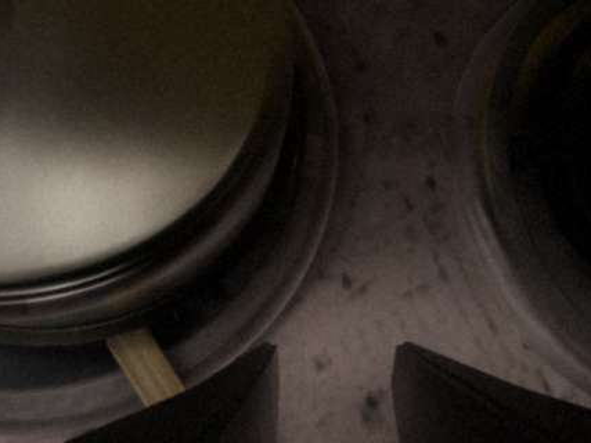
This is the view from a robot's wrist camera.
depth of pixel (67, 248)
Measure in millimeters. ~76mm
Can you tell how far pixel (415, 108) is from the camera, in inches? ~5.6in
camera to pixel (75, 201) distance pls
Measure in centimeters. ~7.8cm
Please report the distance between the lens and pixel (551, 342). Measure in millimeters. ~124mm
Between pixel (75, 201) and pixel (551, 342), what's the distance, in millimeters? ~110mm
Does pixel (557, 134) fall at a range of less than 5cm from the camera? no
